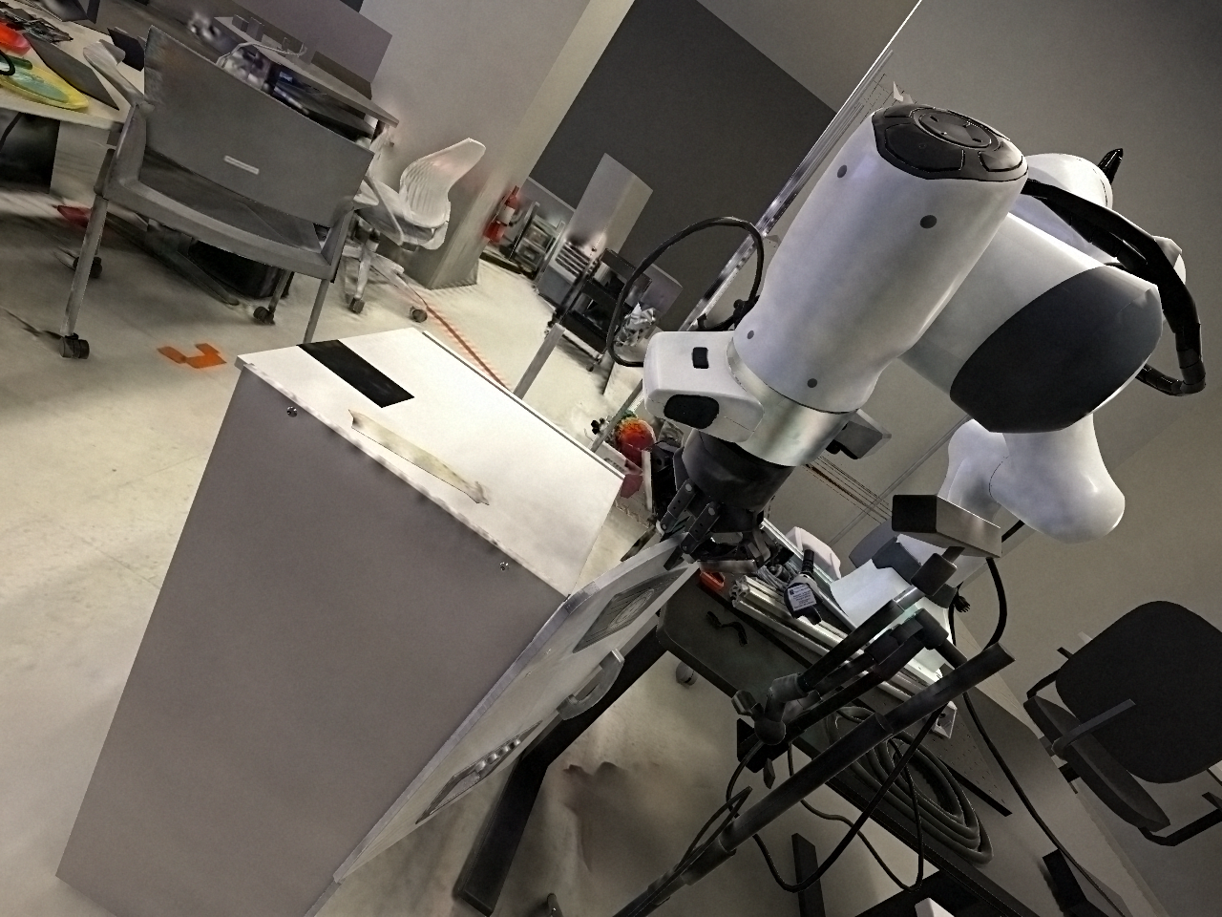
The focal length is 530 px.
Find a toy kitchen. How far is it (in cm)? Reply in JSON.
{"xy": [445, 560], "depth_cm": 40.1}
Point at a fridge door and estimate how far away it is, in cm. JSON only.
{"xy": [568, 635], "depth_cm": 43.1}
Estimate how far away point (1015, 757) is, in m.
1.04
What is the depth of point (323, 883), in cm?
57.4
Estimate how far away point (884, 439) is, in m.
0.38
